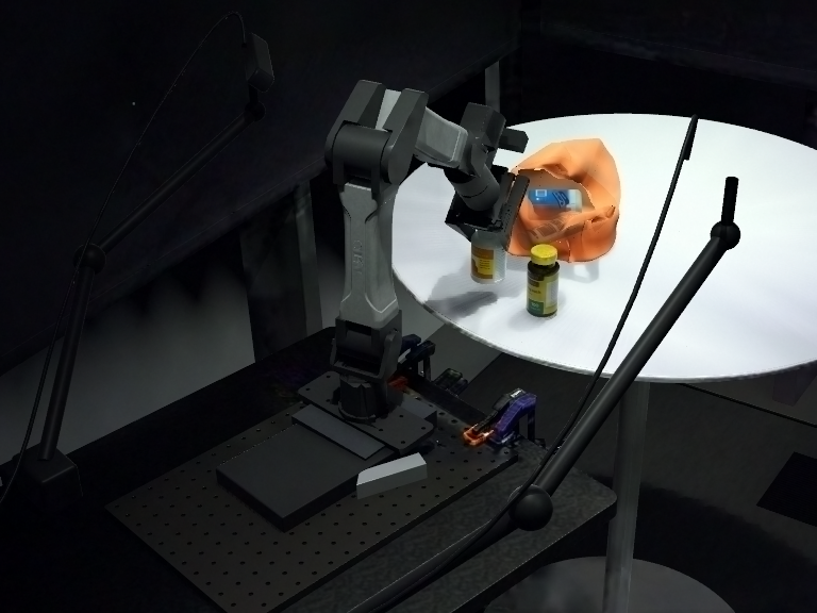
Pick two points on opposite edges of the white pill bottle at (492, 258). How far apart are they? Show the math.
Actual size ≈ 5.3 cm
Edge pixels: (471, 258), (506, 258)
Size in pixels = 506 - 471 = 35 px
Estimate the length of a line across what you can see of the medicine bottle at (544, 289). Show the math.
Actual size ≈ 4.8 cm
Edge pixels: (526, 289), (558, 290)
Size in pixels = √((558 - 526)² + (290 - 289)²) = 32 px
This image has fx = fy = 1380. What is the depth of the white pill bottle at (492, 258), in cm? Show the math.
Depth = focal length · actual size / size in pixels = 1380 · 5.3 / 35 = 209.0 cm
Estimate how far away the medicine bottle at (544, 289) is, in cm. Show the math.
Depth = focal length · actual size / size in pixels = 1380 · 4.8 / 32 = 207.0 cm
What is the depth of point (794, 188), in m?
2.477
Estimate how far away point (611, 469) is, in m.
3.488
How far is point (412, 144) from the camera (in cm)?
171.2
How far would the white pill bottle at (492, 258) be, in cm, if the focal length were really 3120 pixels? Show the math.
Depth = focal length · actual size / size in pixels = 3120 · 5.3 / 35 = 472.5 cm
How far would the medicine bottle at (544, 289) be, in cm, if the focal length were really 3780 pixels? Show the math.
Depth = focal length · actual size / size in pixels = 3780 · 4.8 / 32 = 567.0 cm
